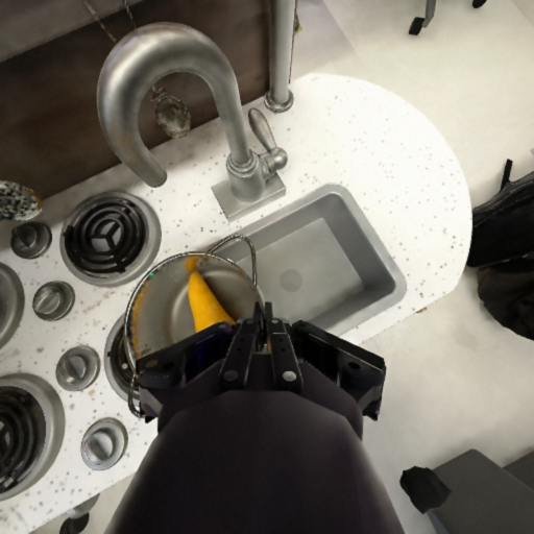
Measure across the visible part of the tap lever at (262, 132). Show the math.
True span ≈ 7.8 cm
Endpoints: (251, 108), (280, 169)
Span in pixels = √((280 - 251)² + (169 - 108)²) = 68 px
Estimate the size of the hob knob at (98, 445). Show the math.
True span ≈ 3.4 cm
Endpoints: (89, 436), (110, 457)
Span in pixels = √((110 - 89)² + (457 - 436)²) = 30 px
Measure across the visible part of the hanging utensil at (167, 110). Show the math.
True span ≈ 3.2 cm
Endpoints: (155, 116), (183, 103)
Span in pixels = √((183 - 155)² + (116 - 103)²) = 31 px
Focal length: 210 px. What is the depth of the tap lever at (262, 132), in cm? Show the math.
Depth = focal length × true span / span in pixels = 210 × 7.8 / 68 = 24.1 cm
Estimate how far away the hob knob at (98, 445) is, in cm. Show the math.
Depth = focal length × true span / span in pixels = 210 × 3.4 / 30 = 23.8 cm
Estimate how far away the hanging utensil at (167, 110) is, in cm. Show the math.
Depth = focal length × true span / span in pixels = 210 × 3.2 / 31 = 21.7 cm
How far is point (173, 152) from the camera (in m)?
0.307
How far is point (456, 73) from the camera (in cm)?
98.0
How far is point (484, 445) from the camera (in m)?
0.739
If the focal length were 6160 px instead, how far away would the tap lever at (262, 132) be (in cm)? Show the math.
Depth = focal length × true span / span in pixels = 6160 × 7.8 / 68 = 706.6 cm
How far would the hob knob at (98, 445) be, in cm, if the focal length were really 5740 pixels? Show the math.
Depth = focal length × true span / span in pixels = 5740 × 3.4 / 30 = 650.5 cm
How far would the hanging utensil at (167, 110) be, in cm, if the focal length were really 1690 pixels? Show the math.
Depth = focal length × true span / span in pixels = 1690 × 3.2 / 31 = 174.5 cm
